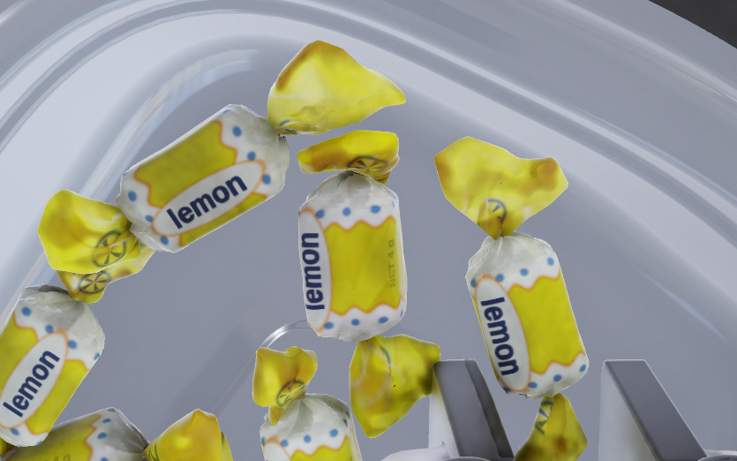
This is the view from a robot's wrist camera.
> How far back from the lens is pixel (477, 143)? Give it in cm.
15.2
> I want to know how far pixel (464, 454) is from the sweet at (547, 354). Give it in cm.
2.7
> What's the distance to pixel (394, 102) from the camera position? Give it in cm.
14.7
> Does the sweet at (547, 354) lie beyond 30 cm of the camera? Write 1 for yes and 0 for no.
0
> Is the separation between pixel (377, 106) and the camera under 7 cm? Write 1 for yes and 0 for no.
0
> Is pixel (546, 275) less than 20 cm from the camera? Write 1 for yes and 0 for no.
1
